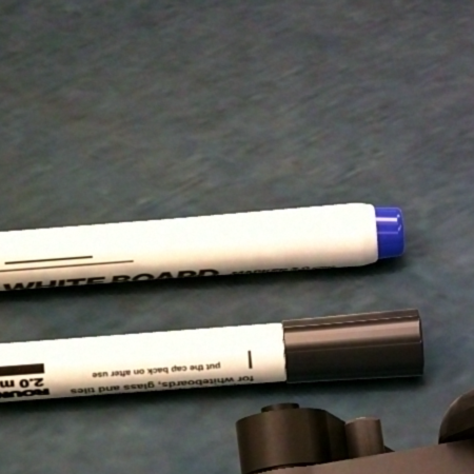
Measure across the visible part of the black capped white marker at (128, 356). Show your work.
Real span ~ 1.4 cm
Endpoints: (127, 335), (131, 392)
Apparent span = sqrt((131 - 127)**2 + (392 - 335)**2) = 57 px
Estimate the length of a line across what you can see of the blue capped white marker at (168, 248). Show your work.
Real span ~ 1.4 cm
Endpoints: (166, 220), (170, 277)
Apparent span = sqrt((170 - 166)**2 + (277 - 220)**2) = 57 px
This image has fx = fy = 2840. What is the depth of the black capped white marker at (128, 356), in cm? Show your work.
Depth = focal length * real span / apparent span = 2840 * 1.4 / 57 = 69.8 cm
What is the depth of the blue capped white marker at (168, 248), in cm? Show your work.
Depth = focal length * real span / apparent span = 2840 * 1.4 / 57 = 69.8 cm
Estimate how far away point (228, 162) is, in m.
0.763
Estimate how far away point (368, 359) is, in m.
0.661
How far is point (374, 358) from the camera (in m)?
0.661
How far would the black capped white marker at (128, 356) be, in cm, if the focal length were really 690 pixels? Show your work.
Depth = focal length * real span / apparent span = 690 * 1.4 / 57 = 16.9 cm
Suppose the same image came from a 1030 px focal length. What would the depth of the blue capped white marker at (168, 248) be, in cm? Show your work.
Depth = focal length * real span / apparent span = 1030 * 1.4 / 57 = 25.3 cm
